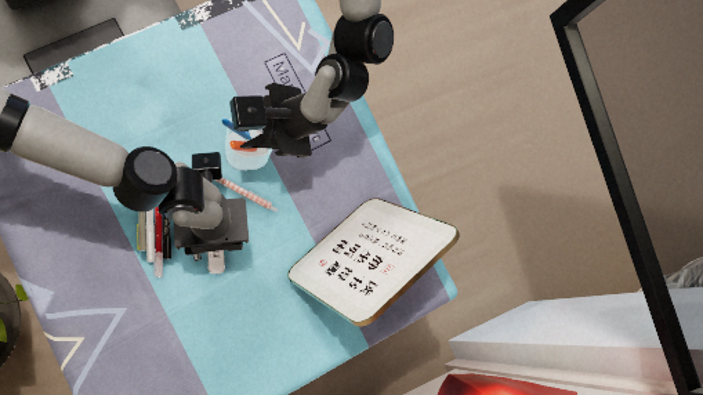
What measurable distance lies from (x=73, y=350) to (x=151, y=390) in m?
0.128

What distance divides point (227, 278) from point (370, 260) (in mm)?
240

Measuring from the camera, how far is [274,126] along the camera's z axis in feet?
3.407

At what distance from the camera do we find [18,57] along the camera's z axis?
4.903 feet

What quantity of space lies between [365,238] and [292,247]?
0.131 m

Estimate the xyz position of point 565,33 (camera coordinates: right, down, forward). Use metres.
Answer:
(0.268, -0.205, 0.939)

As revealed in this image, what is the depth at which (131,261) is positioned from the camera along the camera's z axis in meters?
1.129

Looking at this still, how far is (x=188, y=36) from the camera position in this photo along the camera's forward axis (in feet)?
3.970

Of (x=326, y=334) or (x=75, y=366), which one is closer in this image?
(x=75, y=366)

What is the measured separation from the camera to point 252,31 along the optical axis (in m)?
1.235

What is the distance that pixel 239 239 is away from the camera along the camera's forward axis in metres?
1.025

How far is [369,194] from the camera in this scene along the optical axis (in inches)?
48.34

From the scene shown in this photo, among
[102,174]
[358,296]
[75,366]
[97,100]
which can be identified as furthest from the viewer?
[97,100]

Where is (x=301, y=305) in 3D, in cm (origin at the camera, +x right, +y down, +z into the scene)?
(-7.9, 17.2, 117.2)

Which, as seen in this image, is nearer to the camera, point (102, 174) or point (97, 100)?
point (102, 174)

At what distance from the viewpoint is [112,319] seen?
3.638 ft

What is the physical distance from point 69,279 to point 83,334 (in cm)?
8.5

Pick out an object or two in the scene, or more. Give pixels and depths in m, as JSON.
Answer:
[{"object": "white calligraphy sign", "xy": [387, 234], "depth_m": 1.105}, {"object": "pink checkered pen", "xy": [228, 184], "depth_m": 1.171}]
